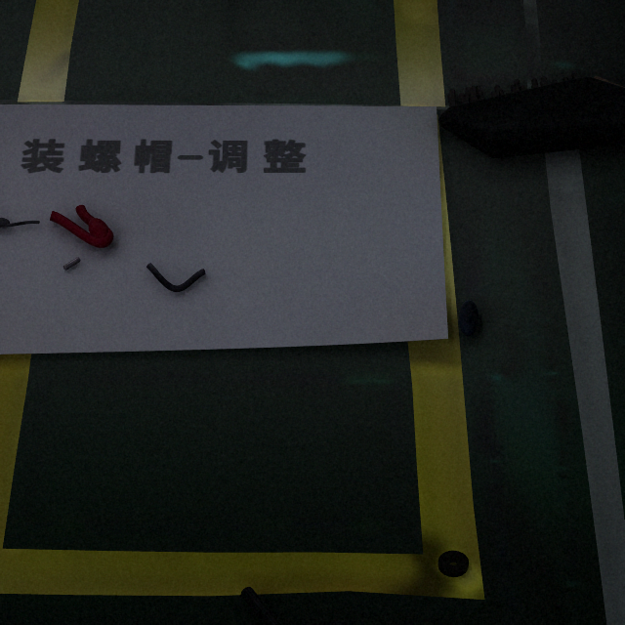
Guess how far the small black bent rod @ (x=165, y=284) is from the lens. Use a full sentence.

The distance from the camera to the small black bent rod @ (x=165, y=284) is 37.5 inches.

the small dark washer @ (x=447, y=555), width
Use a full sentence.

The true width of the small dark washer @ (x=447, y=555) is 0.4 inches.

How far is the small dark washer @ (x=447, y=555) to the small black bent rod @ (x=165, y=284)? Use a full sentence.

The distance of the small dark washer @ (x=447, y=555) from the small black bent rod @ (x=165, y=284) is about 6.9 inches.

